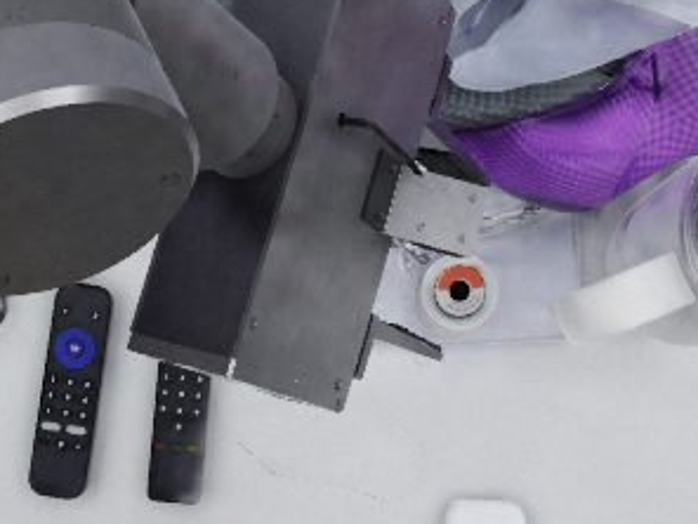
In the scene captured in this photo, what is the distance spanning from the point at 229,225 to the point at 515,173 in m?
0.33

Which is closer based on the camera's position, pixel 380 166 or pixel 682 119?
pixel 380 166

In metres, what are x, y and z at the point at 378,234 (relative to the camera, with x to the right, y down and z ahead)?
(0.011, -0.010, 0.422)

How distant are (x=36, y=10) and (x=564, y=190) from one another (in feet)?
1.58

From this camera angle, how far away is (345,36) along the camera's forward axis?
376 millimetres

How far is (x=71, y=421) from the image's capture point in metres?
0.72

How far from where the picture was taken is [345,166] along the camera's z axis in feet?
1.28

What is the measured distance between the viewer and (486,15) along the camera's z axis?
25.86 inches

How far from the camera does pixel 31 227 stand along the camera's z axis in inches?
8.37

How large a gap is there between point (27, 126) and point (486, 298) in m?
0.45

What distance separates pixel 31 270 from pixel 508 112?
0.46 m

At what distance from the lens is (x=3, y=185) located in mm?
199

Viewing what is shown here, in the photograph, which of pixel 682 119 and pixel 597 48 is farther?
pixel 682 119

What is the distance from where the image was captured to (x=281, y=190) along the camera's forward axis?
361 mm

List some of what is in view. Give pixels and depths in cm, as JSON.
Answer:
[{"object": "black remote", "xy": [81, 326], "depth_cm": 72.6}]

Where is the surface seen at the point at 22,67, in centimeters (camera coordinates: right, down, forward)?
(-5.4, -3.2, 19.0)

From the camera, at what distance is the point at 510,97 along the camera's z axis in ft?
2.13

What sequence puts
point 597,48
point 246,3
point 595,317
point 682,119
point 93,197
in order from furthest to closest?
point 682,119 > point 597,48 > point 595,317 > point 246,3 > point 93,197
